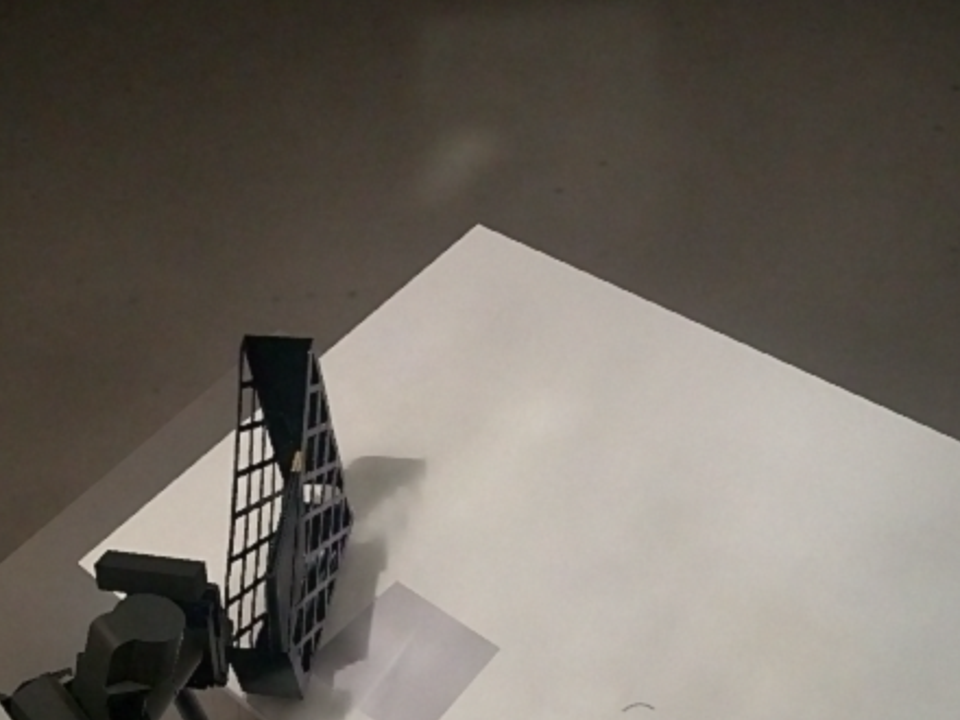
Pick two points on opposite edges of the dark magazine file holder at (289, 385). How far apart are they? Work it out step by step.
True span: about 38.0 cm
Edge pixels: (279, 698), (301, 338)
Span in the image = sqrt((301 - 279)^2 + (698 - 338)^2) = 361 px
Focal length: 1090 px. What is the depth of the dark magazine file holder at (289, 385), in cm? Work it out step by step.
Distance from the camera = focal length * true span / span in the image = 1090 * 38.0 / 361 = 114.7 cm
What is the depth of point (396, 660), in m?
1.19
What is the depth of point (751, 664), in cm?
114.1
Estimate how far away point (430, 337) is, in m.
1.50
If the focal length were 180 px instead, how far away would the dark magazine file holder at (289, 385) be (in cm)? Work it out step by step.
Distance from the camera = focal length * true span / span in the image = 180 * 38.0 / 361 = 18.9 cm
